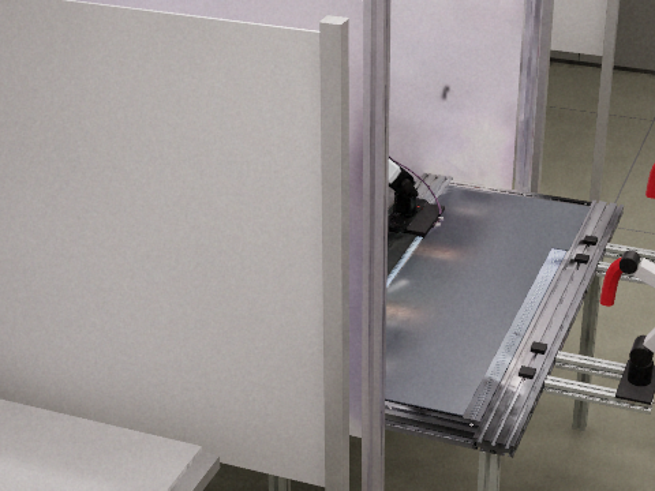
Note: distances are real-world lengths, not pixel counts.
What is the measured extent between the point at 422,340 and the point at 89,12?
3.778 feet

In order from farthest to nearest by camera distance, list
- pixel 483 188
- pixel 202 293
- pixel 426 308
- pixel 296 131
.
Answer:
pixel 483 188 > pixel 426 308 > pixel 202 293 > pixel 296 131

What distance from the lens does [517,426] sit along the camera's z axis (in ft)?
9.248

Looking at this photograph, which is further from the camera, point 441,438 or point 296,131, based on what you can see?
point 441,438

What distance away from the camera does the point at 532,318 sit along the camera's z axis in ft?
10.579

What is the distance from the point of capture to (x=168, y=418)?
281.5 centimetres

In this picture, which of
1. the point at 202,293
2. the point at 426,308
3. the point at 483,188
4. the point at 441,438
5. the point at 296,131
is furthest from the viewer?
the point at 483,188

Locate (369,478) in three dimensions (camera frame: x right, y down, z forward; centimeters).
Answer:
(9.1, 50.9, 289.2)

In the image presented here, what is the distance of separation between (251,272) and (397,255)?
0.995 meters

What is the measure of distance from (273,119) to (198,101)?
151mm

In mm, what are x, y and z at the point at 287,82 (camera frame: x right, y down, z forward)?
(-71, -289, 2349)

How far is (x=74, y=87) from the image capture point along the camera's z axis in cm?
252.9

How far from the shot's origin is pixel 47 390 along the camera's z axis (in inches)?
114.77

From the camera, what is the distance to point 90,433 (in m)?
2.814

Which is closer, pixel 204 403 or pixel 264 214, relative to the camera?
pixel 264 214

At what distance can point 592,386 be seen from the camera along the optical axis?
2948mm

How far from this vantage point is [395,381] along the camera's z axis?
9.747 feet

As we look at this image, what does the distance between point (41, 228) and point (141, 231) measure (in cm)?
23.5

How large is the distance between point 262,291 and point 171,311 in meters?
0.224

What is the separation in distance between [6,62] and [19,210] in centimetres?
32.1

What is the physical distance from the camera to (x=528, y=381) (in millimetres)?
2971

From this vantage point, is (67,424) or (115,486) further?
(67,424)

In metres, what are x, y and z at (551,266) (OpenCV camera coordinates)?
(0.588, 0.055, 3.447)
